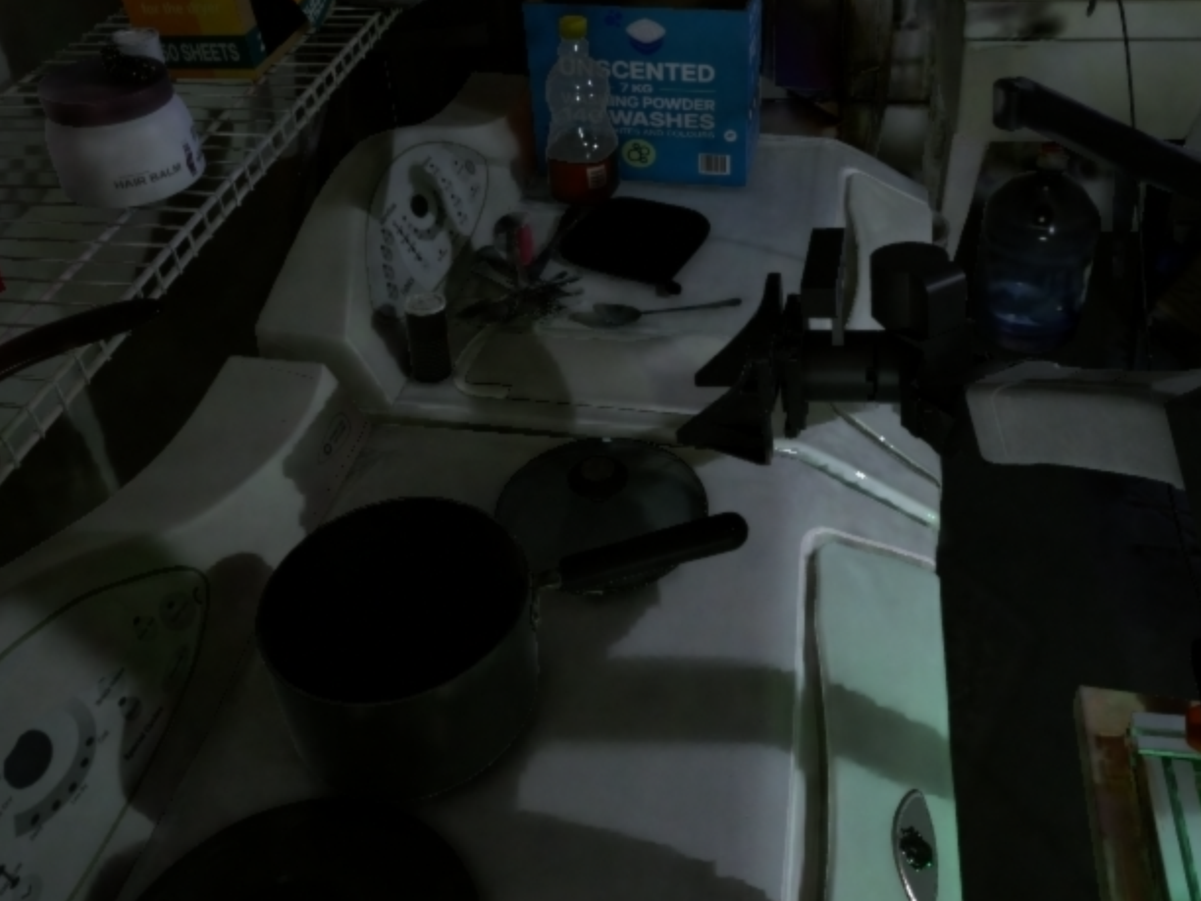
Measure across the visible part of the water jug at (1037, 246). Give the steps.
Real span ≈ 26.0 cm
Edge pixels: (979, 237), (1094, 256)
Apparent span = √((1094 − 979)² + (256 − 237)²) = 117 px
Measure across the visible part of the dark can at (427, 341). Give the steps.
Real span ≈ 9.4 cm
Edge pixels: (422, 292), (432, 382)
Apparent span = √((432 − 422)² + (382 − 292)²) = 91 px
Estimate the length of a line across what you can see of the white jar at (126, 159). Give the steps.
Real span ≈ 6.3 cm
Edge pixels: (120, 123), (135, 205)
Apparent span = √((135 − 120)² + (205 − 123)²) = 83 px
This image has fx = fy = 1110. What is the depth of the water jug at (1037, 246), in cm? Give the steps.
Distance = focal length × real span / apparent span = 1110 × 26.0 / 117 = 246.7 cm
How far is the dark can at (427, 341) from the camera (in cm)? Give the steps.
Distance = focal length × real span / apparent span = 1110 × 9.4 / 91 = 114.7 cm
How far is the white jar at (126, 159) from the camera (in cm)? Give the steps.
Distance = focal length × real span / apparent span = 1110 × 6.3 / 83 = 84.3 cm
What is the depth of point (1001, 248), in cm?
253.3
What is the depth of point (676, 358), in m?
1.156
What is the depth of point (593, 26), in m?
1.405
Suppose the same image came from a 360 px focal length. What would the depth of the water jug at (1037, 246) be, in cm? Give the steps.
Distance = focal length × real span / apparent span = 360 × 26.0 / 117 = 80.0 cm
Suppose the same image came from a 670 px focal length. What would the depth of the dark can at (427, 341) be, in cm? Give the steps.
Distance = focal length × real span / apparent span = 670 × 9.4 / 91 = 69.2 cm
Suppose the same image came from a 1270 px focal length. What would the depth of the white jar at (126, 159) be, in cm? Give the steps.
Distance = focal length × real span / apparent span = 1270 × 6.3 / 83 = 96.4 cm
